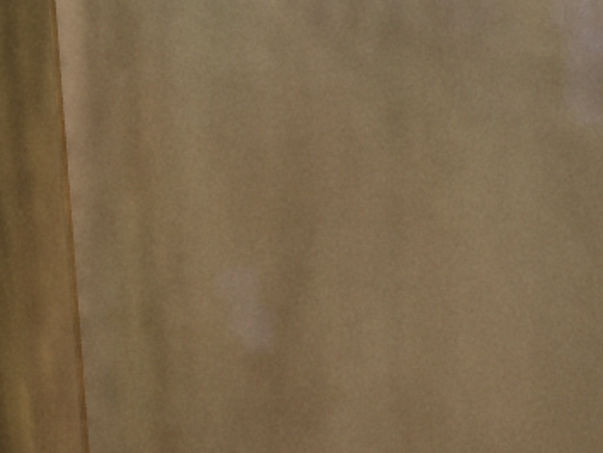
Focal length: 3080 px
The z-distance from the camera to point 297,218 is 89.0 cm.
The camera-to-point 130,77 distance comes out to 91.0 cm.
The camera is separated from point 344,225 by 87.7 cm.
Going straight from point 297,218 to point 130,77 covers 6.8 cm.
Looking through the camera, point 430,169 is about 84.2 cm away.
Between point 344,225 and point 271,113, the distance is 3.8 cm.
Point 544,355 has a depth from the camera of 84.7 cm.
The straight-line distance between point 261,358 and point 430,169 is 11.7 cm.
